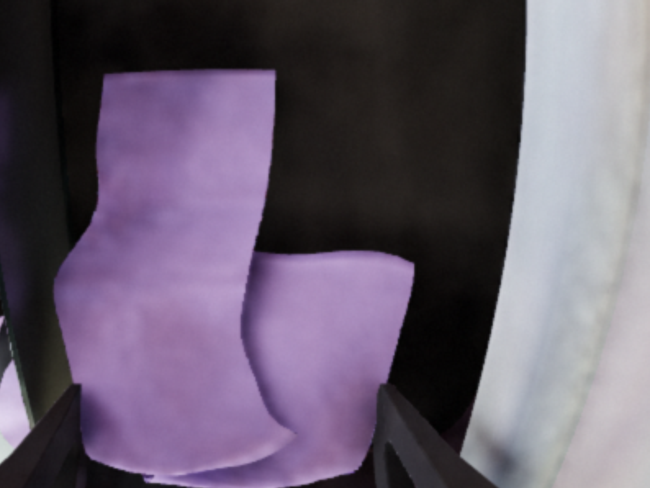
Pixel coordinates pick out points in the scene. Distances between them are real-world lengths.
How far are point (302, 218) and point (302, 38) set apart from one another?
5.8 centimetres

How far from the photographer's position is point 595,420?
11.9 cm

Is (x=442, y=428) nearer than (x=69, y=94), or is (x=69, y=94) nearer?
(x=69, y=94)

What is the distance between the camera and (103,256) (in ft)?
0.428

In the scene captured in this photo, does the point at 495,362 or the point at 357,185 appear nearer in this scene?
the point at 495,362

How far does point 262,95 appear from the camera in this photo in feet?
0.466

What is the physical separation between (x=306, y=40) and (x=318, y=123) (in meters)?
0.027

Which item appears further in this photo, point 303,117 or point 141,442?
point 303,117

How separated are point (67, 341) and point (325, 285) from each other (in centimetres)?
6.9

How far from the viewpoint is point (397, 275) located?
0.143 metres

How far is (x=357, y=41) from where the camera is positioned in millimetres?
159

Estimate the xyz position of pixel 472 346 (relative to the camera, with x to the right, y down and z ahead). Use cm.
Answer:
(5.8, 3.8, 19.9)

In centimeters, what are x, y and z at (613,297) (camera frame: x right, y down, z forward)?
(6.6, 0.9, 10.8)

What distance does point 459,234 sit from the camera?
184mm

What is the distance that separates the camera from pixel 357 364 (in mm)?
136

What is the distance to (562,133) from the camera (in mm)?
98

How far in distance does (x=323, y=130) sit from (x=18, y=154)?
0.296ft
